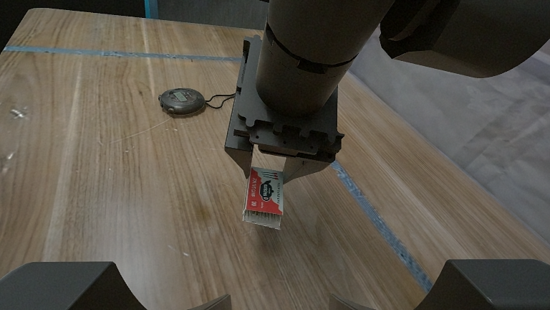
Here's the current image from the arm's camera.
The image puts the point at column 238, row 273 at a depth of 245 mm.
Of the point at column 117, row 217 and the point at column 228, row 196, the more remote from the camera is the point at column 228, row 196.
Measured from the camera, the point at column 41, row 62 is 414 mm away.
The estimated distance from the point at column 535, row 189 to the point at column 20, row 62 is 858 mm.
The distance from the camera to the point at column 535, row 189 minus the distance to the point at column 236, row 210 comes out to 92 mm.
The point at column 20, row 62 has a depth from the camera of 403 mm.
